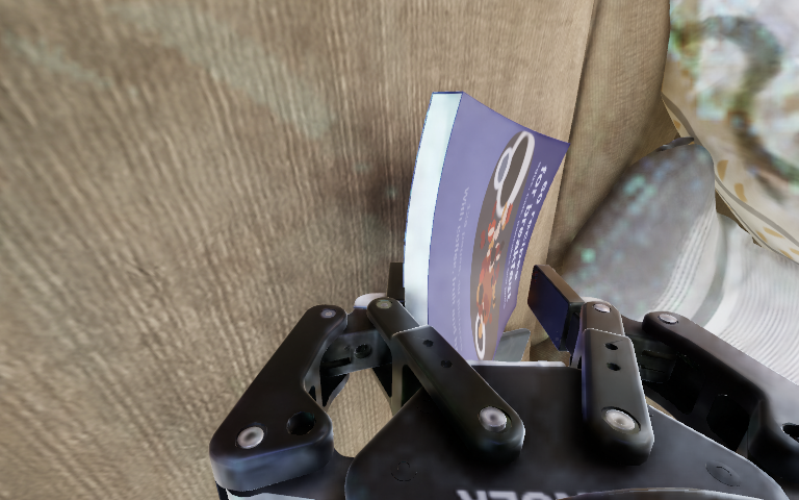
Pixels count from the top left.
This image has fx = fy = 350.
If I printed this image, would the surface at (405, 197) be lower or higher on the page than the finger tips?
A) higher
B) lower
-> A)
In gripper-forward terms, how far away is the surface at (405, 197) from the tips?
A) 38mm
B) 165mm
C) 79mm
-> A)
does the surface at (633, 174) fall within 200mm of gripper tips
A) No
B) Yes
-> A)
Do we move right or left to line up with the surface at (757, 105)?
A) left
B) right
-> B)
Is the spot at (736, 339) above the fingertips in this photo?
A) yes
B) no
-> B)
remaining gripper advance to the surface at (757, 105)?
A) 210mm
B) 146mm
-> A)
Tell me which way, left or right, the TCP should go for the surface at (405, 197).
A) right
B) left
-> B)
